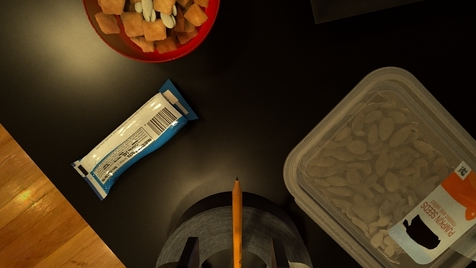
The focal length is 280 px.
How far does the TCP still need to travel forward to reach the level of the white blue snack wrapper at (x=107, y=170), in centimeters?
10.5 cm
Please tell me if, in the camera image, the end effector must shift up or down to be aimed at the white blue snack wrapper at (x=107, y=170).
Up
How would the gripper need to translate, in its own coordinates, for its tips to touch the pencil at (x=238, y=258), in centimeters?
Right by 0.2 cm; down by 4.8 cm; forward by 7.2 cm
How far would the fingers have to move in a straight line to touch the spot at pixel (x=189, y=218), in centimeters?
8.7 cm
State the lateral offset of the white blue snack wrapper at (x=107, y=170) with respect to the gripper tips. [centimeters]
Left by 13.4 cm
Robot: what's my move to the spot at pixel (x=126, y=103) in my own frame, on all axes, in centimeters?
Left by 11.8 cm; up by 9.9 cm; forward by 12.0 cm
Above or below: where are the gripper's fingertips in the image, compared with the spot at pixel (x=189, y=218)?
Below
